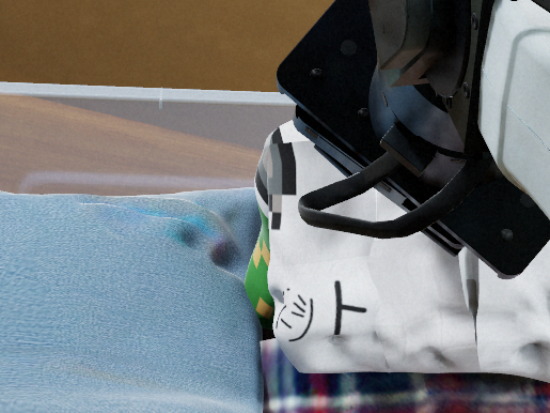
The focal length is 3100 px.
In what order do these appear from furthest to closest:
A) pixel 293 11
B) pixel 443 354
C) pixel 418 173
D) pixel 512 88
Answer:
pixel 293 11 → pixel 443 354 → pixel 418 173 → pixel 512 88

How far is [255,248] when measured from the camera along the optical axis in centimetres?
116.1

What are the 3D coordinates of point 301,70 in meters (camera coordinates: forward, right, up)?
(0.988, 0.008, 0.043)

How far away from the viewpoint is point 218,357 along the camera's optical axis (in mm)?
1135

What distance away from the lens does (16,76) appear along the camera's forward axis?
1463mm

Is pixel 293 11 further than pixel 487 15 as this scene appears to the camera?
Yes

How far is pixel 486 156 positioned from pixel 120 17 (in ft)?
1.687

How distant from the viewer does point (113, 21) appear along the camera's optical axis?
1.425 meters

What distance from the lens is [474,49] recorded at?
0.804 metres

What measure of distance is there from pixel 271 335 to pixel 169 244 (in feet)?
0.173

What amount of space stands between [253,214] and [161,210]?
0.050 meters

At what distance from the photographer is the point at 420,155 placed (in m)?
0.940

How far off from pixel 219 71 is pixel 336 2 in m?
0.434

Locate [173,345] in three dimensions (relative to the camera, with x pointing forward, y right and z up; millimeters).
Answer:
(1133, -37, -50)

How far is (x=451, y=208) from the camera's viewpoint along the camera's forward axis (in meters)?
0.892

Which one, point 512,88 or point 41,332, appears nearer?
point 512,88

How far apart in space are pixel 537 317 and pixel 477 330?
21 millimetres

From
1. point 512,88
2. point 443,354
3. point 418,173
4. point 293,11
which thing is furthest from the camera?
point 293,11

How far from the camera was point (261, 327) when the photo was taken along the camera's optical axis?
3.822ft

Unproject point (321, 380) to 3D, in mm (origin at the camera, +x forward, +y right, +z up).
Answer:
(1141, 17, -64)

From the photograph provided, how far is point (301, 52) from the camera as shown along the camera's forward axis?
98.8 centimetres

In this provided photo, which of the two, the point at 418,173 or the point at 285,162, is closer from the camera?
the point at 418,173

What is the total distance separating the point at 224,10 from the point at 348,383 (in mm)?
305
